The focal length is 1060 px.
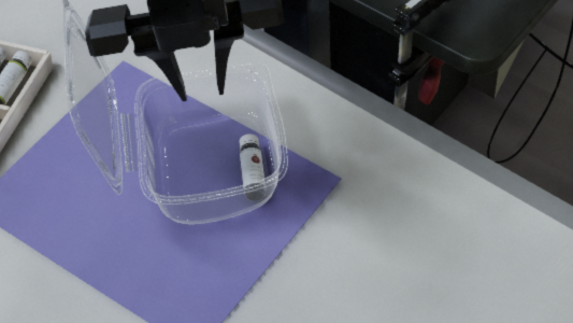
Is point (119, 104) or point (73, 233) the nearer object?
point (73, 233)

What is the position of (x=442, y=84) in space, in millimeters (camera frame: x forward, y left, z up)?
(2089, -308, 152)

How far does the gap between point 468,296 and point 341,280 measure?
134 millimetres

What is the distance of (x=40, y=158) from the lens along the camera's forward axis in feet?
4.061

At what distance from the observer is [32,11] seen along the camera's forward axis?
138.9 cm

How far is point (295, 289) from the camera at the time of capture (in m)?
1.115

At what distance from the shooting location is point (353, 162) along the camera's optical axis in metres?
1.212

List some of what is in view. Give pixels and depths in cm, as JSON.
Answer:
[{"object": "clear plastic container", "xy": [199, 182], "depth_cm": 120.2}, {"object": "bottle", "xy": [252, 160], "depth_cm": 118.5}]

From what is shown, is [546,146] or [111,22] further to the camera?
[546,146]

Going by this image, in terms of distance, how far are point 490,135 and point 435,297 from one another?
1.088 metres

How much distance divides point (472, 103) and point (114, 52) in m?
1.296

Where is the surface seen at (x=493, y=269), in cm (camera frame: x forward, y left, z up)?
(111.4, -22.0, -11.5)

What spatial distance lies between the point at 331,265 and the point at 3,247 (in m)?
0.356

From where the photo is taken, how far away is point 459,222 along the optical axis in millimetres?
1154

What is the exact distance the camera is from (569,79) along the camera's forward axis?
2.216 m

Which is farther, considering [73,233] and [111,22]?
[73,233]

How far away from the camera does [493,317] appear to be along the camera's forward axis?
42.53 inches

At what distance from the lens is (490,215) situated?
1.156m
